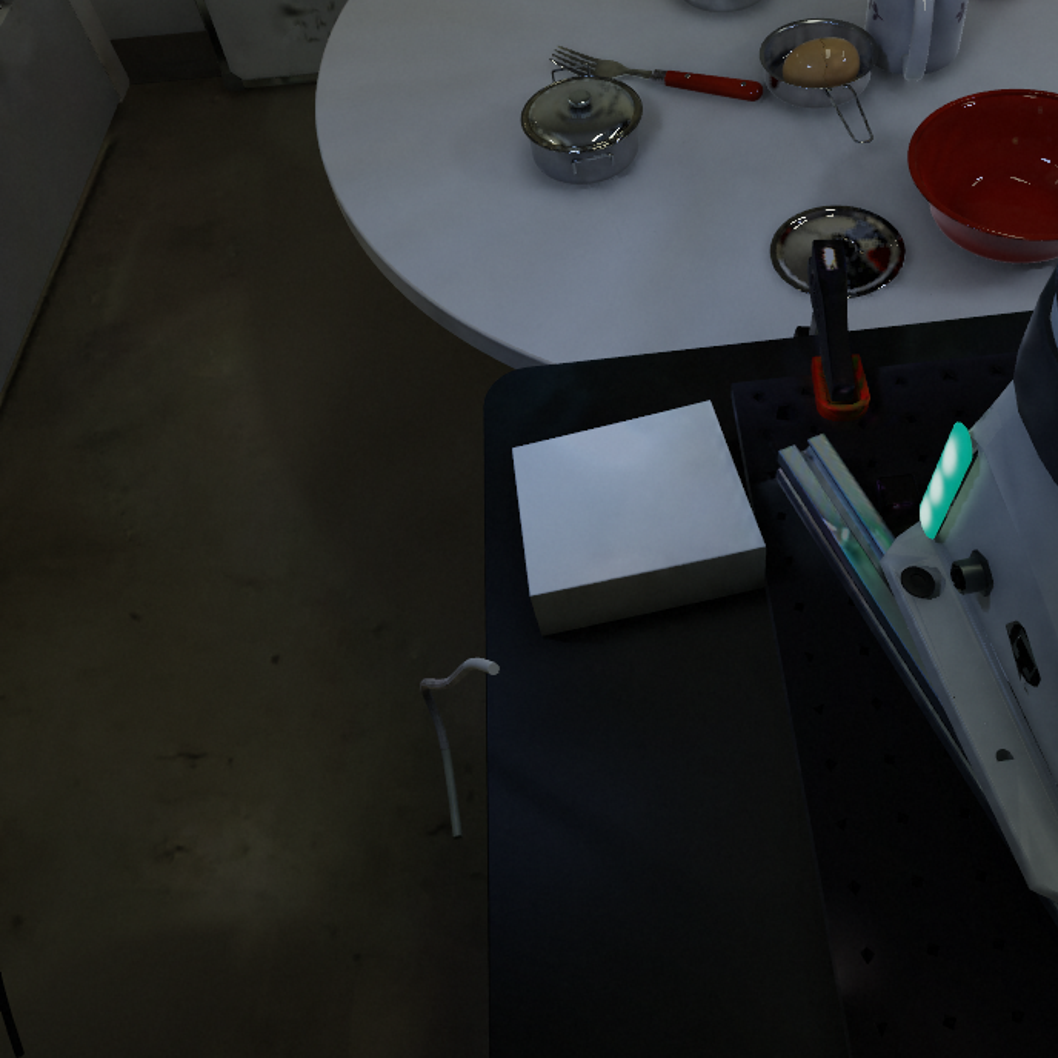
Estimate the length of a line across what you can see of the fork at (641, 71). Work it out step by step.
Actual span: about 19.5 cm
Edge pixels: (552, 56), (762, 93)
Apparent span = sqrt((762 - 552)^2 + (93 - 56)^2) = 213 px
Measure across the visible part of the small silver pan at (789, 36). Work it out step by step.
Actual span: about 8.7 cm
Edge pixels: (764, 76), (868, 82)
Apparent span = sqrt((868 - 764)^2 + (82 - 76)^2) = 104 px
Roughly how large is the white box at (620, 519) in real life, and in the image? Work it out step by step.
Actual span: about 10.8 cm
Edge pixels: (523, 542), (745, 492)
Apparent span = sqrt((745 - 523)^2 + (542 - 492)^2) = 228 px
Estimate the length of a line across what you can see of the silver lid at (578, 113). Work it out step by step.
Actual span: about 9.4 cm
Edge pixels: (524, 113), (639, 113)
Apparent span = 639 - 524 = 115 px
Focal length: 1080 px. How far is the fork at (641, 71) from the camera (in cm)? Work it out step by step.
Depth = focal length * actual span / apparent span = 1080 * 19.5 / 213 = 98.9 cm
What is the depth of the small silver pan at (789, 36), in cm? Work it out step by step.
Depth = focal length * actual span / apparent span = 1080 * 8.7 / 104 = 90.3 cm
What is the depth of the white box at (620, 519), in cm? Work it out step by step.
Depth = focal length * actual span / apparent span = 1080 * 10.8 / 228 = 51.2 cm
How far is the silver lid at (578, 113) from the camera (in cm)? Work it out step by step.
Depth = focal length * actual span / apparent span = 1080 * 9.4 / 115 = 88.3 cm
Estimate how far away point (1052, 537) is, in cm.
37.3
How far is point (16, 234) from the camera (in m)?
1.901
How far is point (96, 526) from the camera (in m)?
1.660
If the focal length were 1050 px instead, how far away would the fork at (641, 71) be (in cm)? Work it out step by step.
Depth = focal length * actual span / apparent span = 1050 * 19.5 / 213 = 96.1 cm
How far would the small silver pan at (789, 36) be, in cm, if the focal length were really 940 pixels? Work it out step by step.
Depth = focal length * actual span / apparent span = 940 * 8.7 / 104 = 78.6 cm
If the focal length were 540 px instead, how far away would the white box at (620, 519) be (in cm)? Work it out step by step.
Depth = focal length * actual span / apparent span = 540 * 10.8 / 228 = 25.6 cm
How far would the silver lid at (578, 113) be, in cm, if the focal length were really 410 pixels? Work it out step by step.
Depth = focal length * actual span / apparent span = 410 * 9.4 / 115 = 33.5 cm
